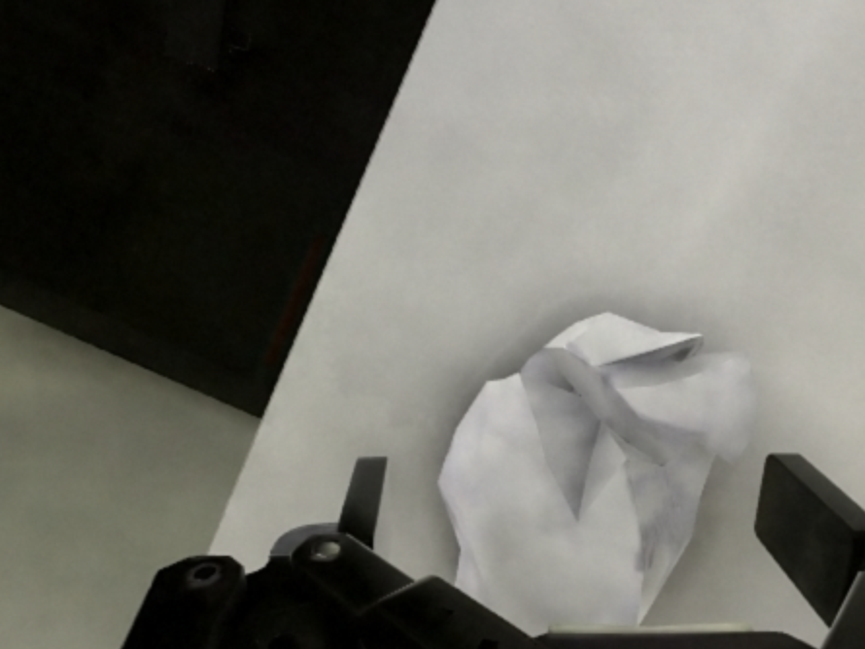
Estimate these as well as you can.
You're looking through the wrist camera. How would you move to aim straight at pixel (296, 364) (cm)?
Left 7.0 centimetres; up 2.1 centimetres.
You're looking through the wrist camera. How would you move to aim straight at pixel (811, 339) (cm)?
Right 6.6 centimetres; up 2.8 centimetres.
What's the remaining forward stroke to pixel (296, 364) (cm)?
Roughly 2.1 centimetres.
